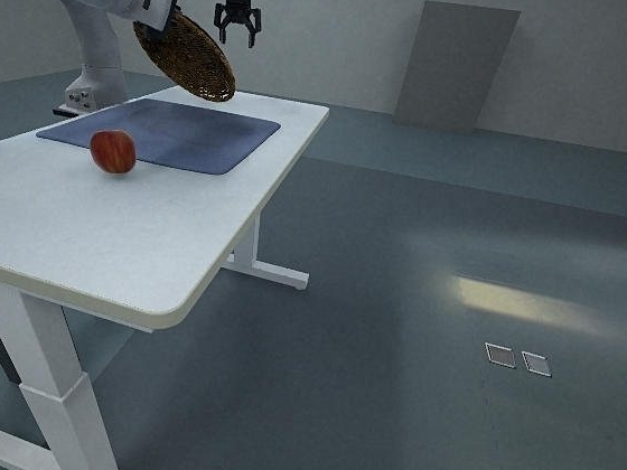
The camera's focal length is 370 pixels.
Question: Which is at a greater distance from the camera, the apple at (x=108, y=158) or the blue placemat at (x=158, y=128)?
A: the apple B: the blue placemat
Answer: B

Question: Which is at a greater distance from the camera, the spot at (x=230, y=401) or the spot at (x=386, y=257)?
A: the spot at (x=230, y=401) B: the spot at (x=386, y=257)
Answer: B

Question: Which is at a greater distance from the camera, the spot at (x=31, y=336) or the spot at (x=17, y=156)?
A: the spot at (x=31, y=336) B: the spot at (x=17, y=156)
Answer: B

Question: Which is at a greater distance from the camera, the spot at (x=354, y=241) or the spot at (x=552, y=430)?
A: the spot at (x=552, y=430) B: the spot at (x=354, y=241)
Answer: B

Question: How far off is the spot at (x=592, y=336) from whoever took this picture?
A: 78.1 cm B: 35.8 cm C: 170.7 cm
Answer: C

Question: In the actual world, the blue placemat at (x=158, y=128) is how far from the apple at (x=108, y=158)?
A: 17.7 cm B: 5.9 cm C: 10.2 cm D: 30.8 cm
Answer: D

